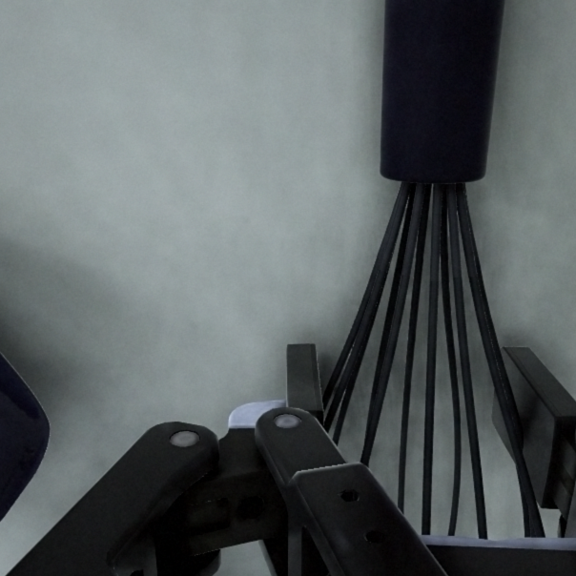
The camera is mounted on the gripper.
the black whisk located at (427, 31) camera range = 4.7in
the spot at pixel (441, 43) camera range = 4.7in
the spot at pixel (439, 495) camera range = 7.2in
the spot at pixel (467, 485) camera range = 7.1in
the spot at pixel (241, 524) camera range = 4.6in
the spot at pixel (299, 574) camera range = 3.9in
